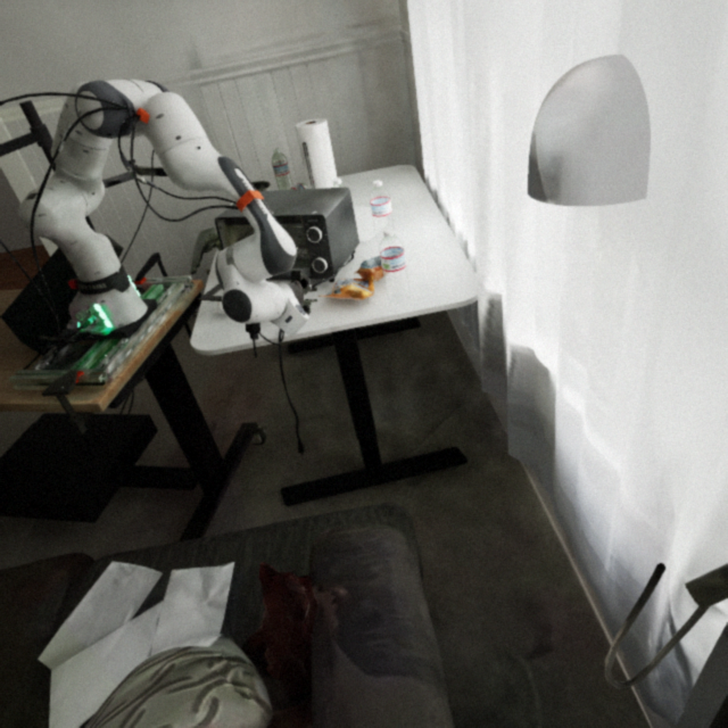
Range to the orange snack bag at (349, 289)? -> Around 1.45 metres.
I want to know how far the orange snack bag at (349, 289) is from the paper towel roll at (314, 137). -> They're about 0.82 metres apart.
Give me the depth of the paper towel roll at (314, 137). -> It's roughly 1.97 metres from the lens.
What depth would a depth sensor at the camera report for the clear water bottle at (393, 274)? -> About 1.38 metres.
From the camera, how far is point (386, 375)? -> Its depth is about 2.42 metres.
Point (85, 274) is how far from the camera? -> The camera is 1.39 metres from point (85, 274).
Depth-wise, which is further back, point (59, 507) or point (405, 337)? -> Point (405, 337) is farther.
Kindly provide the distance between the clear water bottle at (393, 274) and point (324, 338). -> I'd say 1.33 metres.
